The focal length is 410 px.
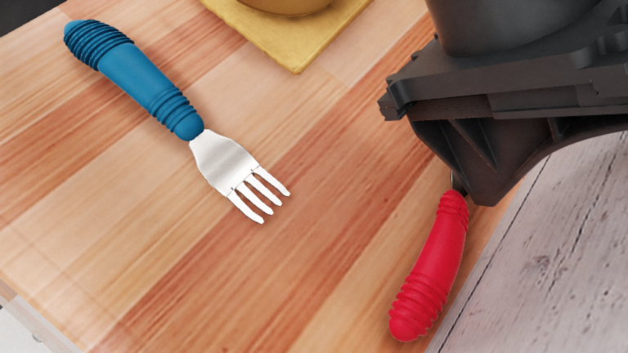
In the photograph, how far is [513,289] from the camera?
0.174 metres

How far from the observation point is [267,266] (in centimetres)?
19.7

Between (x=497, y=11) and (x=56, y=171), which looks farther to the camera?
(x=56, y=171)

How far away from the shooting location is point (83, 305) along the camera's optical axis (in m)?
0.172

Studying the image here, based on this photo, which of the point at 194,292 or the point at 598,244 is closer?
the point at 598,244

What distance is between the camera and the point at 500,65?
13.3cm

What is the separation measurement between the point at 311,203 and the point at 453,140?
80 mm

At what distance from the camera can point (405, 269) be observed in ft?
0.703

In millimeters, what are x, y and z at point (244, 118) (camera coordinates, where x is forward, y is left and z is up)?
(223, 38, 32)

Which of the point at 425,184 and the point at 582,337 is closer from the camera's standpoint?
the point at 582,337

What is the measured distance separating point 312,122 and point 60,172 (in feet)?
0.419

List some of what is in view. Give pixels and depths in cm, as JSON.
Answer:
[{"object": "fork", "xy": [89, 42], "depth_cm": 19.9}, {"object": "utensil", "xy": [418, 290], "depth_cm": 18.8}]

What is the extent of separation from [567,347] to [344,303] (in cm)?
9.8

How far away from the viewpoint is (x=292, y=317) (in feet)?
0.628

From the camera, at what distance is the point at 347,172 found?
227mm

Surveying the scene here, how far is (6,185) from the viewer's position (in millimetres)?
182

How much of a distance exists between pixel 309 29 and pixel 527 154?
0.144m

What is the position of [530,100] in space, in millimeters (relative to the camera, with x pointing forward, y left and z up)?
(137, -72, 25)
